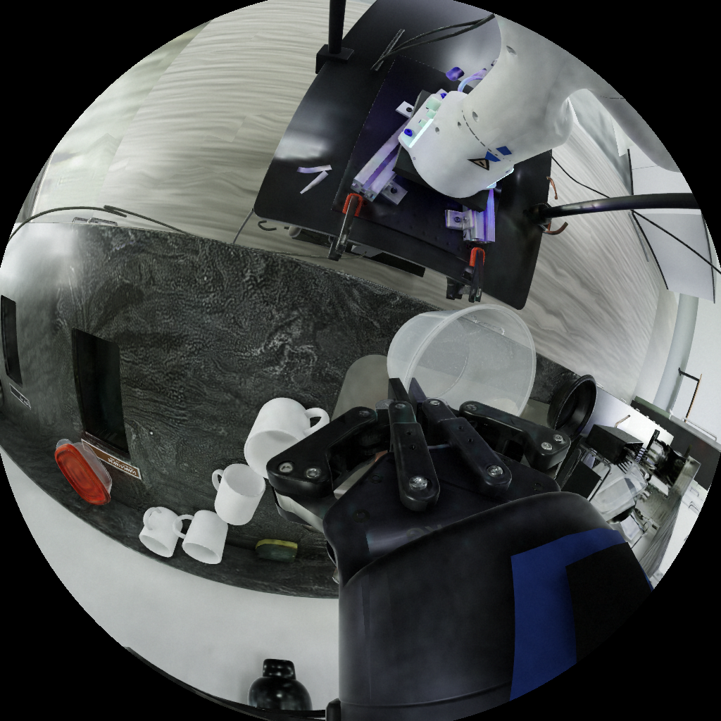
Depth comparison between point 464,553 and the black round container at pixel 572,408: which is farther?

the black round container at pixel 572,408

For point 393,98 and the green yellow sponge at pixel 276,550, whose distance to the camera is larger?

the green yellow sponge at pixel 276,550

Which is nearer to us in this shot, the white mug at pixel 233,487 or point 571,297?

the white mug at pixel 233,487

the depth at point 499,260?

~18.0 in

Camera distance of point 352,315?

~12.8 in

Estimate the camera's range to point 311,201.

~14.8 in

For this image, determine the depth of point 136,477.

~13.5 in

Taking depth into account, what's the distance between the green yellow sponge at pixel 276,550 and the white mug at pixel 233,487?

~7.6 in

